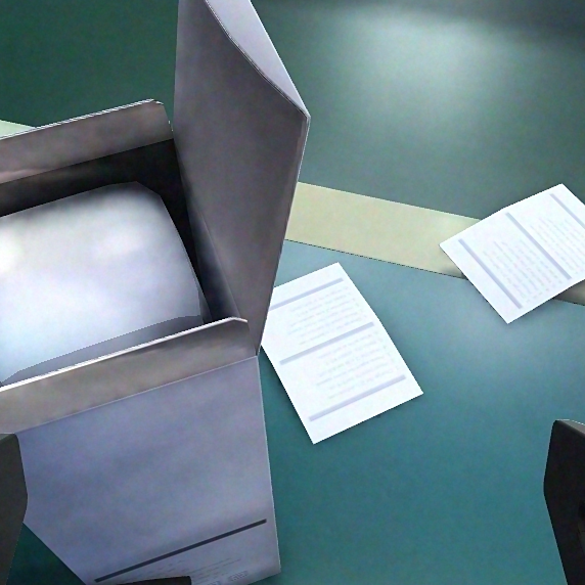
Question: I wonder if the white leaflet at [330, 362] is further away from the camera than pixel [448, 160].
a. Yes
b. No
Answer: b

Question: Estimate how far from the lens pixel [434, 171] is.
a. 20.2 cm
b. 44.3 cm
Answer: b

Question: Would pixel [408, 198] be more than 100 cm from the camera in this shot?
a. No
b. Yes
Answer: a

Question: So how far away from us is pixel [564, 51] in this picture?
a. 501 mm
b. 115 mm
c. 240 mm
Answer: a

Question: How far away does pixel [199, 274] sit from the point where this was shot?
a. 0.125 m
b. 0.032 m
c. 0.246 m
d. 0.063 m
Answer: c

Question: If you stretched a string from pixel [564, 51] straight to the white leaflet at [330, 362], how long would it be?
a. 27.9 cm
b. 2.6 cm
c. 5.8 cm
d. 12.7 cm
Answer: a

